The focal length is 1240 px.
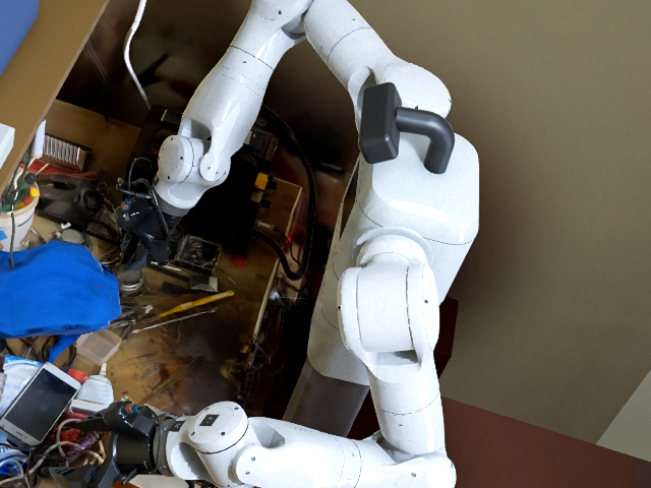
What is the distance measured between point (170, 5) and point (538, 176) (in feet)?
2.812

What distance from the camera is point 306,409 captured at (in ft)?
6.686

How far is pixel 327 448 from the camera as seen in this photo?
162.4cm

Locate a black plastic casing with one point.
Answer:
(76, 202)

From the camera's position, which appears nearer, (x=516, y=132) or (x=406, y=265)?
(x=406, y=265)

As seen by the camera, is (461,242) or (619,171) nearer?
(461,242)

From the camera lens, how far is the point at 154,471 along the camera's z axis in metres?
1.583

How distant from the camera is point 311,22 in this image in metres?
1.960

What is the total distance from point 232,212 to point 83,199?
0.276 meters

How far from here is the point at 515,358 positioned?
120.66 inches

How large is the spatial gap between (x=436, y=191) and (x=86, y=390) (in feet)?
2.329

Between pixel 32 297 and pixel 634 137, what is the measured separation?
126.9 cm

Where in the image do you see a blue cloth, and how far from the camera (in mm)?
[57, 302], 2022 mm

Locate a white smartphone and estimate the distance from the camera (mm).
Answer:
[20,423], 1936 mm

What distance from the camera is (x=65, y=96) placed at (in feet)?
8.990

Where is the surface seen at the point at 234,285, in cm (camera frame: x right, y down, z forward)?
(-16.8, 7.6, 228.6)

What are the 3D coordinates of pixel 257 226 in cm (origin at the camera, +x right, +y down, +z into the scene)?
(-13.1, -3.5, 240.5)

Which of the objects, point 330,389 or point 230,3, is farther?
point 230,3

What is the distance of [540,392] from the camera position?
3.136 metres

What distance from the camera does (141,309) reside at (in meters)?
2.190
